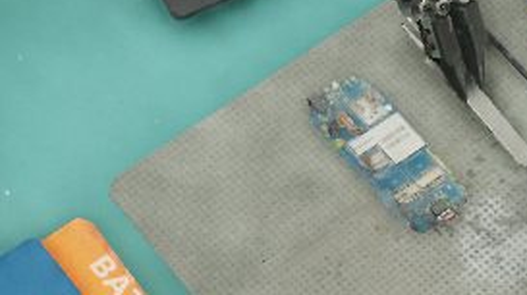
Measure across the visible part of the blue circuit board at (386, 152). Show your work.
True size ~ 4.8 cm
Opposite edges: (359, 177), (415, 128)
Apparent size = sqrt((415 - 359)**2 + (177 - 128)**2) = 74 px
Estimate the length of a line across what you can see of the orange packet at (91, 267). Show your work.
True size ~ 3.2 cm
Opposite edges: (73, 282), (113, 252)
Apparent size = sqrt((113 - 73)**2 + (282 - 252)**2) = 50 px
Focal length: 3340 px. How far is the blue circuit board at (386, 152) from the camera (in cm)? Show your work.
Depth = focal length * true size / apparent size = 3340 * 4.8 / 74 = 216.6 cm
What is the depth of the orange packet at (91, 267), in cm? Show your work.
Depth = focal length * true size / apparent size = 3340 * 3.2 / 50 = 213.8 cm
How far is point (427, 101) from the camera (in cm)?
211.9
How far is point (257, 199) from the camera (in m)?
2.08
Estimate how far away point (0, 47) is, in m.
2.13
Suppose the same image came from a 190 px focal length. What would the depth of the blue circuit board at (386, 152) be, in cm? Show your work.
Depth = focal length * true size / apparent size = 190 * 4.8 / 74 = 12.3 cm
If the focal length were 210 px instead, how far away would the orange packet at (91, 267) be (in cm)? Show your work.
Depth = focal length * true size / apparent size = 210 * 3.2 / 50 = 13.4 cm
